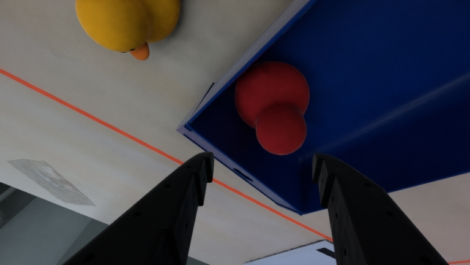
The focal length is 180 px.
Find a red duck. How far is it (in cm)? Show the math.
Location: (274, 85)
Opposite edges: (267, 150), (275, 61)
Apparent size = sqrt((275 - 267)**2 + (150 - 61)**2) = 89 px
Real size ~ 4.8 cm
Depth = focal length * real size / apparent size = 180 * 4.8 / 89 = 9.7 cm
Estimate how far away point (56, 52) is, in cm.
13.2
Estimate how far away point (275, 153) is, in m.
0.094
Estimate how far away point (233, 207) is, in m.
0.230
